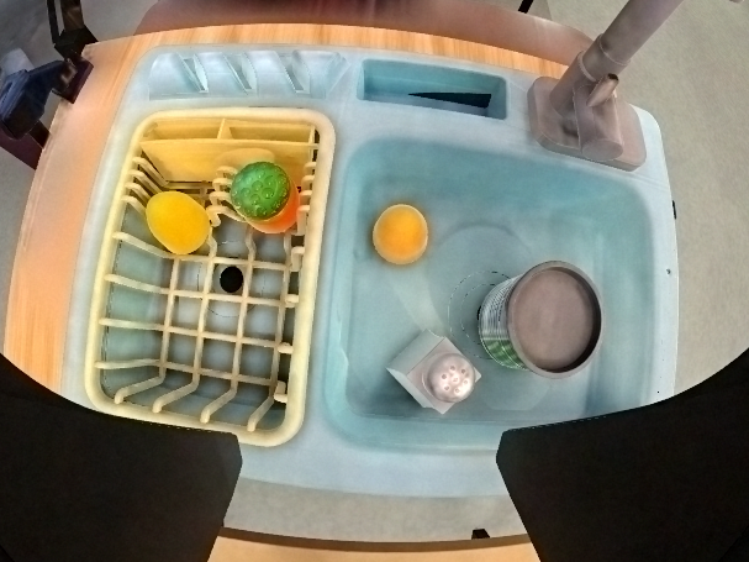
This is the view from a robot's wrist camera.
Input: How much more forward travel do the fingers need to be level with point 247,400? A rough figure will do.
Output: 5 in
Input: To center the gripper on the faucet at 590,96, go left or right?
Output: right
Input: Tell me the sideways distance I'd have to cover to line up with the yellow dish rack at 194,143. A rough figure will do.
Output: left: 4 in
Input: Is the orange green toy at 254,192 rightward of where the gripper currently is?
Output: no
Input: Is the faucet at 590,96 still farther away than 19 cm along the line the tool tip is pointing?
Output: no
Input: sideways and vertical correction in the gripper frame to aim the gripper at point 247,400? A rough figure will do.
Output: left: 3 in, down: 3 in
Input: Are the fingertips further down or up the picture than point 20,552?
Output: up
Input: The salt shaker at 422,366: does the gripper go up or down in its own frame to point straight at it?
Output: down
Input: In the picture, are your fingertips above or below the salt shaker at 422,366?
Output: below
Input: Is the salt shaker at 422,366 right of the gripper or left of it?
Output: right
